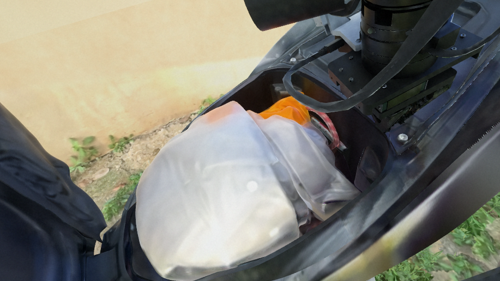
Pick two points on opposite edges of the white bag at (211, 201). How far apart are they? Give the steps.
Real size ≈ 30.2 cm
Endpoints: (141, 247), (320, 130)
Size in the image = √((320 − 141)² + (247 − 130)²) = 214 px
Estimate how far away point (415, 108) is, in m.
0.217
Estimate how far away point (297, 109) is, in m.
0.412
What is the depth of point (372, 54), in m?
0.171
